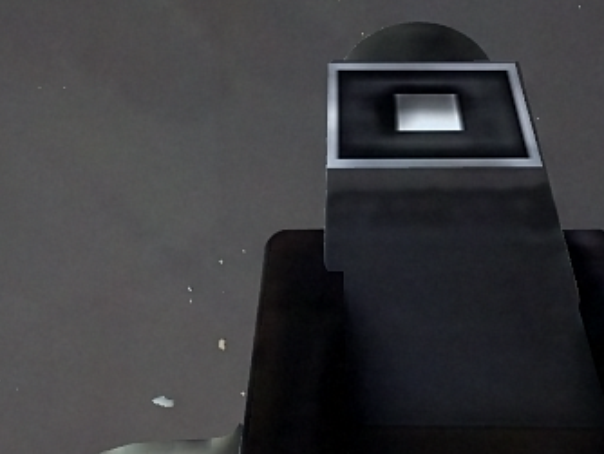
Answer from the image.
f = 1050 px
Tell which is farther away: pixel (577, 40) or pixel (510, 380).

pixel (577, 40)

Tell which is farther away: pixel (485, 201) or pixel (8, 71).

pixel (8, 71)

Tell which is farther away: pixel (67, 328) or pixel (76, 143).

pixel (67, 328)

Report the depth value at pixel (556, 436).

7.0 centimeters

